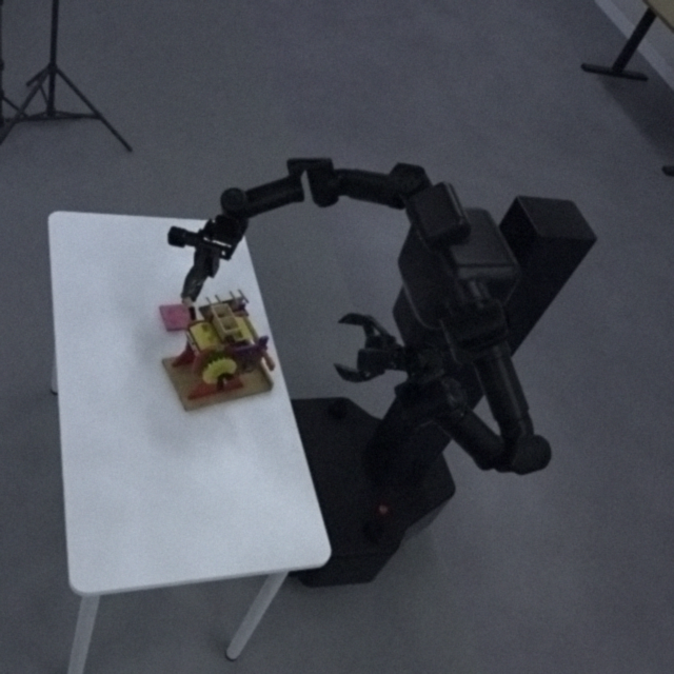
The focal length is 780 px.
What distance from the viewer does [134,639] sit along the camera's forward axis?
7.750 feet

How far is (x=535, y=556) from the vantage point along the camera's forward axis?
300.7cm

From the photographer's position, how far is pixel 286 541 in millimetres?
1847

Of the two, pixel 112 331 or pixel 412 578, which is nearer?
pixel 112 331

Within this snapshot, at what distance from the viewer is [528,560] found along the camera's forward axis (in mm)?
2984

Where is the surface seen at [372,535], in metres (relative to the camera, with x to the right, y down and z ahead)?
(0.111, 0.624, 2.452)

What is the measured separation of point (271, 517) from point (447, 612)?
1149mm

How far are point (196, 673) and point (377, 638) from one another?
0.610 metres

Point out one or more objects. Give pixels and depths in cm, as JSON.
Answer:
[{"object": "yellow pocketed sheet", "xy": [201, 331], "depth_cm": 193.4}, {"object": "gear", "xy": [214, 374], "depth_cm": 190.3}, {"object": "hopper", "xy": [221, 324], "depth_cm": 189.9}]

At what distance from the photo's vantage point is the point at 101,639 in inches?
91.89

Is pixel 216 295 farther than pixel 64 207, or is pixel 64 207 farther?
pixel 64 207

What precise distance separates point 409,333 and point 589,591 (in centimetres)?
156.9

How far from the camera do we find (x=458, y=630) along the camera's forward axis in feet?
8.877

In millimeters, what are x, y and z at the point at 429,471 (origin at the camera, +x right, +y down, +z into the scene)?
(323, 470, 2731)

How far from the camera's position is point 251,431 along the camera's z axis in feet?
6.644

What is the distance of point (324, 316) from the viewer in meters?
3.524

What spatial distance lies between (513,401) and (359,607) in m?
1.235

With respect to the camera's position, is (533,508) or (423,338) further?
(533,508)
